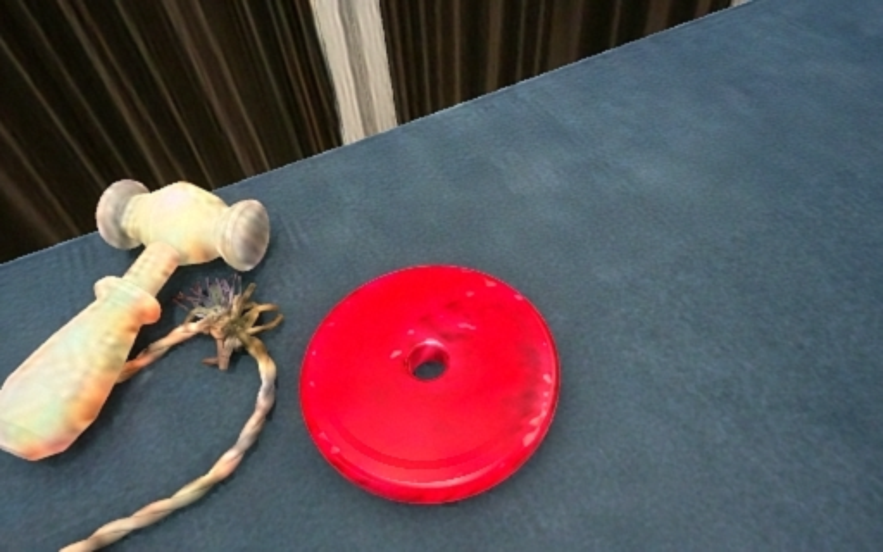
Can I get the width of the red disc near (504, 361)? Roughly is fine. Tell me briefly. -> 9 centimeters or so.
Which is the more faraway one, the cream toy hammer or the cord near (221, 316)? Tell me briefly. -> The cord lies farther out.
Any idea how far the cord near (221, 316) is from the cream toy hammer near (69, 370)? Roughly is fine. Tell me briefly. -> approx 6 centimeters
